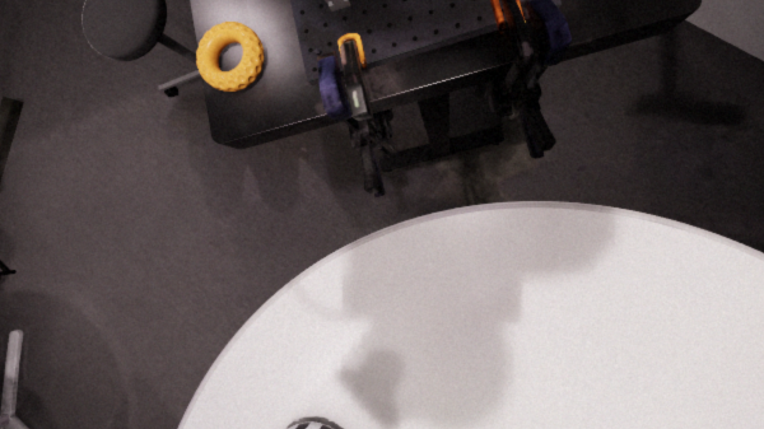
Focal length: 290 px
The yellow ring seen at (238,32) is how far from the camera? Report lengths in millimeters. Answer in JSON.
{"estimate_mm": 358}
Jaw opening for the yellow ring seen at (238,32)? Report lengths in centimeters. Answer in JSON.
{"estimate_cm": 8.7}
